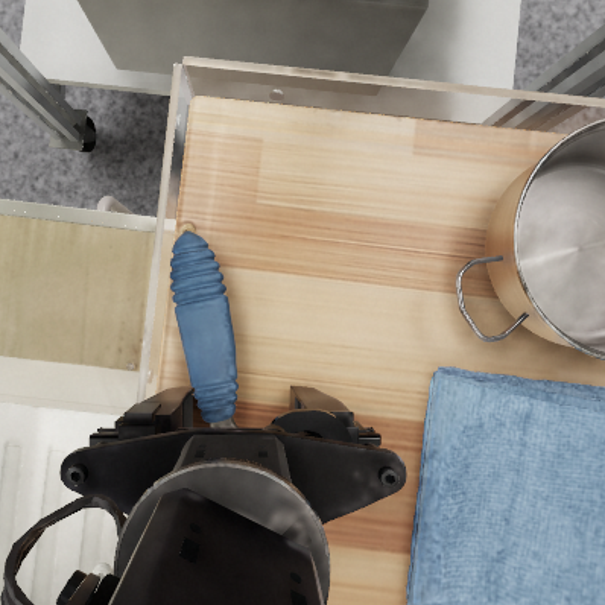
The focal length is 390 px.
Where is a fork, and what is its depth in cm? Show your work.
Pixel: (201, 335)
Opposite edges: (179, 335), (232, 324)
Span in pixels = √((232 - 179)² + (335 - 324)²) = 54 px
Physical span ≈ 2.3 cm
Distance = focal length · physical span / span in pixels = 390 · 2.3 / 54 = 16.6 cm
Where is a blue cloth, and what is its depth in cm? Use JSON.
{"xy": [513, 523], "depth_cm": 17.5}
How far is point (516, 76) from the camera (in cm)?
72.1
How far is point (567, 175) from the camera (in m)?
0.183
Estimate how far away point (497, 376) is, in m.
0.180
